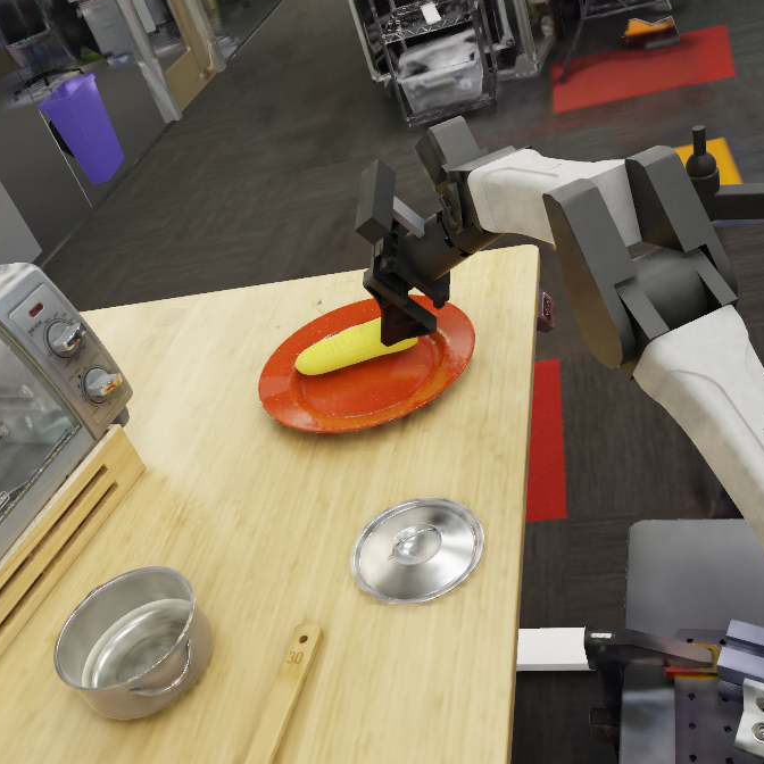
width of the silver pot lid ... 12.1 centimeters
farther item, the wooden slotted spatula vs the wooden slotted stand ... The wooden slotted stand
